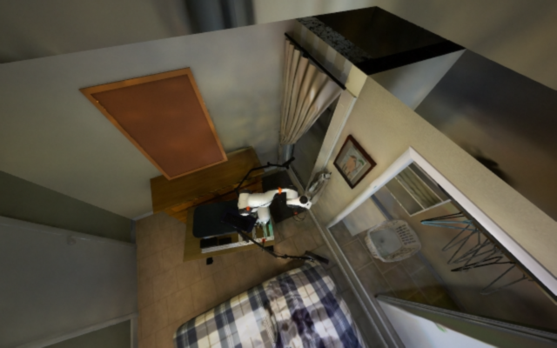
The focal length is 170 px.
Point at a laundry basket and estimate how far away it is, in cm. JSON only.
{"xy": [381, 244], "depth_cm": 222.3}
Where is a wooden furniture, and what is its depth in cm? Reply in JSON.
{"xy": [206, 197], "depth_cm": 214.0}
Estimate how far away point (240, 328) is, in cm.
151.1
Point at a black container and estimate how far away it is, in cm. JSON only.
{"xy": [212, 224], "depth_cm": 177.7}
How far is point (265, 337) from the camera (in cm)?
148.3
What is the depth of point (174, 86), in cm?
139.8
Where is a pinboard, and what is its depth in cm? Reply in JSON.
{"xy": [145, 103], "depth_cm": 140.0}
